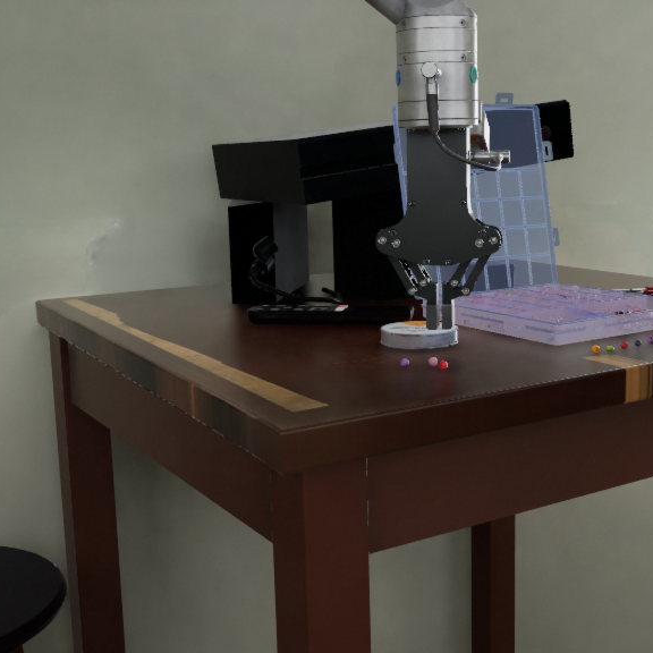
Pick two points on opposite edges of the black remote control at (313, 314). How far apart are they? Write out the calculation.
Physical size ≈ 16.0 cm
Opposite edges: (247, 314), (412, 315)
Apparent size = √((412 − 247)² + (315 − 314)²) = 165 px
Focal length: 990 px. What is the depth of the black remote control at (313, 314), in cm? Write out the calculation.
Depth = focal length × physical size ÷ apparent size = 990 × 16.0 ÷ 165 = 96.0 cm
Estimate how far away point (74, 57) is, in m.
1.173
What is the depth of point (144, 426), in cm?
91.9
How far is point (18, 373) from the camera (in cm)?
119.0
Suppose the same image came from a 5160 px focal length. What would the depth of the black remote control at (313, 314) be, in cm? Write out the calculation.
Depth = focal length × physical size ÷ apparent size = 5160 × 16.0 ÷ 165 = 500.4 cm
